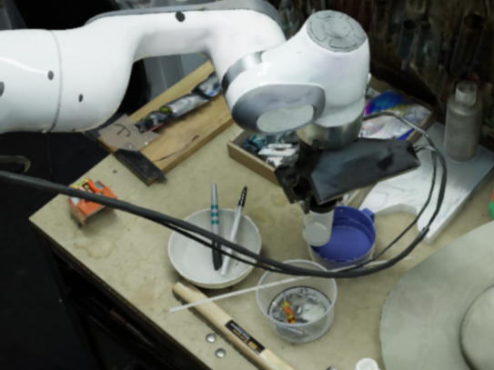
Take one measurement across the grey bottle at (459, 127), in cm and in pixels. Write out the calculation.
Actual size ~ 5.5 cm
Endpoints: (445, 126), (480, 129)
Size in the image = sqrt((480 - 445)**2 + (129 - 126)**2) = 35 px
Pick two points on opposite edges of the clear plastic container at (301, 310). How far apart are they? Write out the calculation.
Actual size ~ 10.3 cm
Endpoints: (266, 319), (334, 303)
Size in the image = sqrt((334 - 266)**2 + (319 - 303)**2) = 70 px
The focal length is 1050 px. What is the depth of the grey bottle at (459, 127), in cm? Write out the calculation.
Distance from the camera = focal length * actual size / size in the image = 1050 * 5.5 / 35 = 165.0 cm
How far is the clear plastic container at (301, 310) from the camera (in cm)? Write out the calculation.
Distance from the camera = focal length * actual size / size in the image = 1050 * 10.3 / 70 = 154.5 cm
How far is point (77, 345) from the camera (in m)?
2.654
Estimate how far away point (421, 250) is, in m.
1.647
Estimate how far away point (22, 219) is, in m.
2.941
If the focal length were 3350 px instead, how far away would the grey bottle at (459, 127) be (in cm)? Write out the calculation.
Distance from the camera = focal length * actual size / size in the image = 3350 * 5.5 / 35 = 526.4 cm
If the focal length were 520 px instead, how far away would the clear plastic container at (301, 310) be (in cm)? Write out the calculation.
Distance from the camera = focal length * actual size / size in the image = 520 * 10.3 / 70 = 76.5 cm
